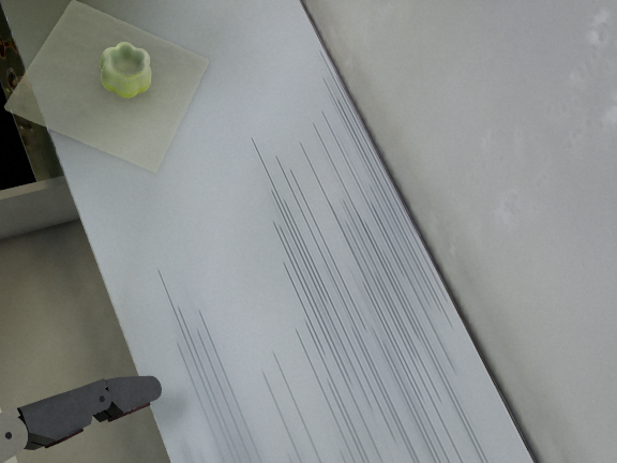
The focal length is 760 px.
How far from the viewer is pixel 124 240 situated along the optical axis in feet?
2.414

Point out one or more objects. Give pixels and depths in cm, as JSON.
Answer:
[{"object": "thin square sheet", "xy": [54, 87], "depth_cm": 78.0}, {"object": "pale green flower-shaped dish", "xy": [128, 70], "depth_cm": 79.9}]

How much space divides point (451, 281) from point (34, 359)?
1.521ft

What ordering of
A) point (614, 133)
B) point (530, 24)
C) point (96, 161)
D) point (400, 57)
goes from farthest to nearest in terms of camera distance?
point (400, 57) > point (96, 161) > point (530, 24) > point (614, 133)

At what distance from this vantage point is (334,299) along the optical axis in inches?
30.57

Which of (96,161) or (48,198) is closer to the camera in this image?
(96,161)

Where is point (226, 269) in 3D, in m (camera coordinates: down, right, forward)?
(0.038, -0.082, 0.755)

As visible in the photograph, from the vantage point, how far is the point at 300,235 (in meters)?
0.796

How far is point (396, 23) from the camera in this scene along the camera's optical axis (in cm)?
80.4

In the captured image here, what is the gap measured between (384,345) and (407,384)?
45 mm

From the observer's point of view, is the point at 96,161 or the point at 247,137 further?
the point at 247,137

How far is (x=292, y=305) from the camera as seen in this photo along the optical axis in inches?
29.91

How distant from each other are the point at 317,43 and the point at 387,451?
18.92 inches

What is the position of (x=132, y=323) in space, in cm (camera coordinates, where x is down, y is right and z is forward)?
(8.5, -16.3, 70.5)

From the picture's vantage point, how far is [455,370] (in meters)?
0.784

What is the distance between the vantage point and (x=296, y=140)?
0.844 m

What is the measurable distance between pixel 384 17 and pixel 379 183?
18.2 centimetres

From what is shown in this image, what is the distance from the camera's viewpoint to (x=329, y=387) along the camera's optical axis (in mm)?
735
